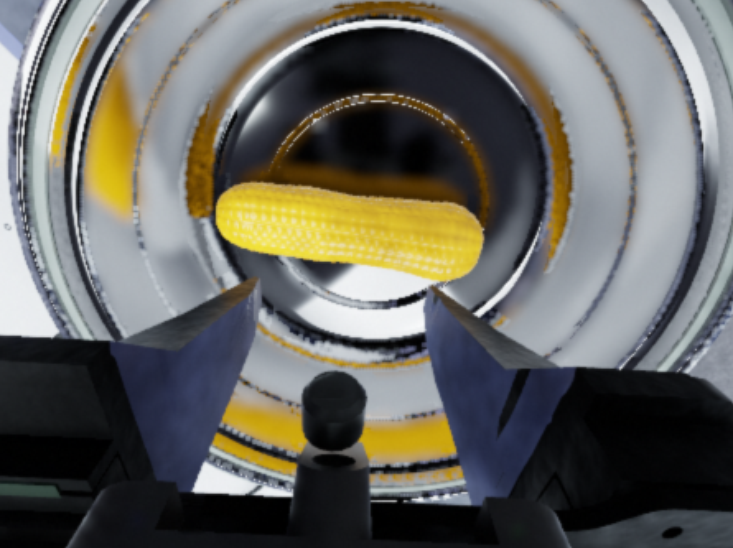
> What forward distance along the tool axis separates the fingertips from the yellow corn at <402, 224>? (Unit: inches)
1.7 inches from the fingertips.
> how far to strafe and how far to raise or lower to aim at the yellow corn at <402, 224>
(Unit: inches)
Go 1.0 inches to the right and 0.5 inches up.
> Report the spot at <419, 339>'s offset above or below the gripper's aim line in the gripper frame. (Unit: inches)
For the arm to point straight at the spot at <419, 339>, its up/down shift in the gripper's own frame is 3.1 inches down.
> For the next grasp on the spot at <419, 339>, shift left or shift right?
Right!
